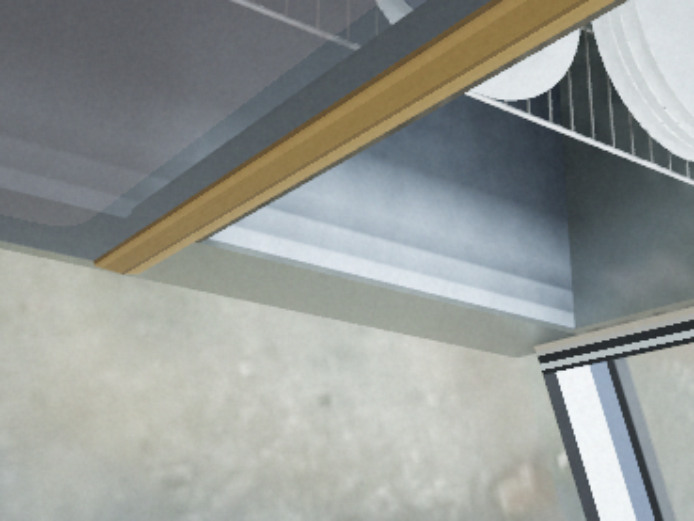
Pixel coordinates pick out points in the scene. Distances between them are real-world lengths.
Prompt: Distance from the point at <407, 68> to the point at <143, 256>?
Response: 378 mm.

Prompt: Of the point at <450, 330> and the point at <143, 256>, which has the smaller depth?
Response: The point at <143, 256>.

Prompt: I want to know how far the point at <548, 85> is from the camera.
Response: 775 mm.

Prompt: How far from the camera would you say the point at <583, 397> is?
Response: 1180 mm.

